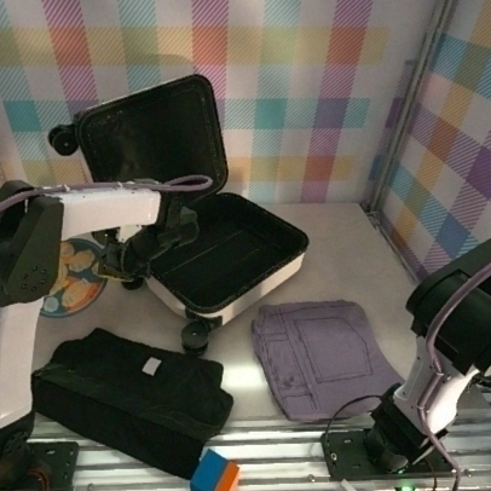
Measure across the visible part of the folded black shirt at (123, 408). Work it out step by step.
Real size ≈ 19.6 cm
Opposite edges: (107, 446), (151, 346)
Size in pixels = √((151 - 107)² + (446 - 346)²) = 109 px
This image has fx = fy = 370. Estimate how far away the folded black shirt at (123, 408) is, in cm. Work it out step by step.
Distance = focal length · real size / size in pixels = 370 · 19.6 / 109 = 66.5 cm
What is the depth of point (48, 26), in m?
0.891
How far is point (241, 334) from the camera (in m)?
0.811
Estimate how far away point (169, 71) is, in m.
0.969
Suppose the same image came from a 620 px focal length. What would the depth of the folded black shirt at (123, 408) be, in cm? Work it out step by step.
Distance = focal length · real size / size in pixels = 620 · 19.6 / 109 = 111.5 cm
